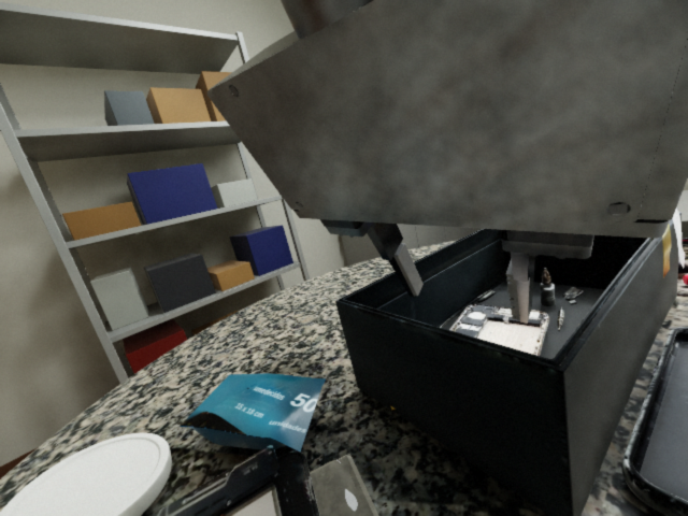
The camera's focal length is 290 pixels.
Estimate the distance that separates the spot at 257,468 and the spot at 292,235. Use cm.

Going straight from the spot at 257,468 to the spot at 292,235 covers 164.3 cm.

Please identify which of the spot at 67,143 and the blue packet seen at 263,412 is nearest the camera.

Out of the spot at 67,143 and the blue packet seen at 263,412, closest to the camera is the blue packet seen at 263,412.

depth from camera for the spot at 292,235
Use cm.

The depth of the spot at 292,235 is 176.1 cm.

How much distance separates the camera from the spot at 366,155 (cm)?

The camera sees the spot at 366,155 at a depth of 10.4 cm.

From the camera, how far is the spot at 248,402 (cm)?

The photo places the spot at 248,402 at a depth of 19.2 cm.

